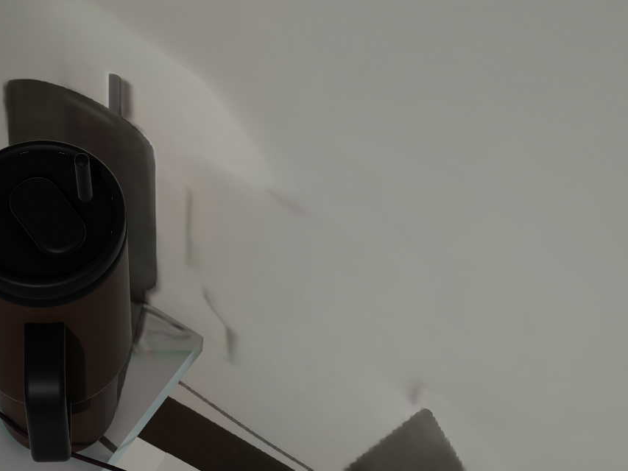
which nearer the surface at <305, 462> vs the surface at <47, 76>: The surface at <47, 76>
the surface at <328, 82> or the surface at <143, 186> farther away: The surface at <143, 186>
measured depth of the brown tumbler at <54, 345>: 1.61 metres
the surface at <307, 462> or the surface at <553, 82> in front: The surface at <553, 82>
